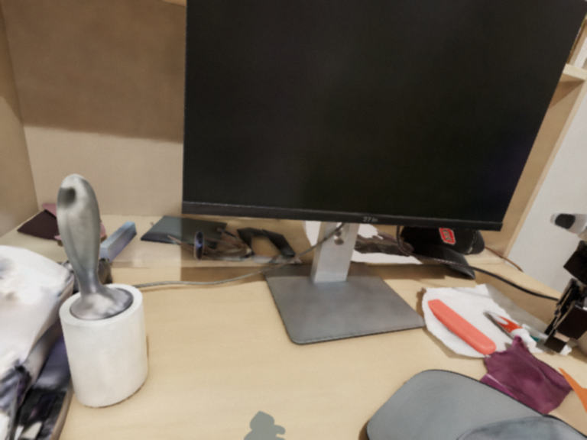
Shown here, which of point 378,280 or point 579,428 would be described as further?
point 378,280

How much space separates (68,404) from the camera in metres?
0.277

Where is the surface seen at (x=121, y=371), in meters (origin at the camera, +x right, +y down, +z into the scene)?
(-0.170, 0.149, 0.277)

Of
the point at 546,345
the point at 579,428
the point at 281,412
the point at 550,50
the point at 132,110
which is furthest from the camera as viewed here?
the point at 132,110

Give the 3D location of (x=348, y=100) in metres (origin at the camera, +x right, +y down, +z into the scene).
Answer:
(0.070, -0.152, 0.358)

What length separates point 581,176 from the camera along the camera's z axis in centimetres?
110.4

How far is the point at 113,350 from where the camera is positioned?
26.4 centimetres

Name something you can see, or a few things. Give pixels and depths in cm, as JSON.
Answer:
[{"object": "small toothpaste tube", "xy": [505, 325], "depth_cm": 49.0}, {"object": "lint roller", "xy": [89, 328], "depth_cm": 24.6}, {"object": "black cable", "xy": [539, 295], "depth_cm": 54.8}]

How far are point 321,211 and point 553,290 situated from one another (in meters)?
0.681

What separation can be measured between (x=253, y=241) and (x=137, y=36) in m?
0.477

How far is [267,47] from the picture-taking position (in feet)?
1.034

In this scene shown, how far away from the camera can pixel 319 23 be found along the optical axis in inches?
12.59

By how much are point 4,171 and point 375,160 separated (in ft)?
2.165

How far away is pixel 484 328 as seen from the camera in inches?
19.55

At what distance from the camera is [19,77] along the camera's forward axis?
535mm

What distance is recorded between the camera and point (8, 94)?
1.711ft

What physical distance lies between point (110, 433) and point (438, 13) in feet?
1.913

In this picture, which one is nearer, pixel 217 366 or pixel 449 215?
pixel 217 366
